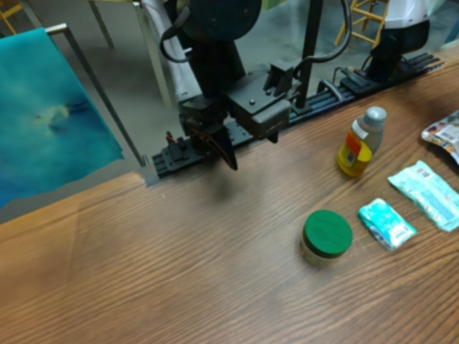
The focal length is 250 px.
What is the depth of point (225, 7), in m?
0.19
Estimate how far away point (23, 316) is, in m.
0.42
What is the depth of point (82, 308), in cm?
41.9
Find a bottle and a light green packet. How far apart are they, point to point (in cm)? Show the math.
Bottle: at (362, 143), depth ≈ 44.2 cm
Light green packet: at (450, 208), depth ≈ 44.8 cm
Offset in the image plane ≈ 19.5 cm
Depth offset = 44.8 - 44.2 = 0.6 cm
Total distance = √(offset in the image plane² + depth offset²) = √(19.5² + 0.6²) = 19.5 cm
